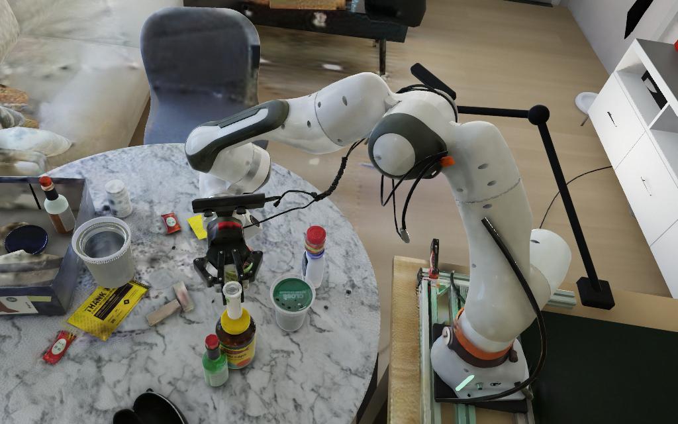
Q: Tell me which of the white tube near [232, 305] and the yellow envelope near [104, 310] sits nearer to the lens.
(A) the white tube (B) the yellow envelope
A: A
Q: Tell me: the surface at [468, 128] or the translucent plastic cup near [285, 311], which is nearer the camera?
(A) the translucent plastic cup near [285, 311] (B) the surface at [468, 128]
A: B
Q: please estimate depth for the green bottle near [218, 358]
(A) 554 mm (B) 949 mm
A: B
Q: Q: distance between the clear plastic tub near [114, 275] and the green bottle near [218, 358]?
(A) 192 mm (B) 953 mm (C) 327 mm (D) 559 mm
A: C
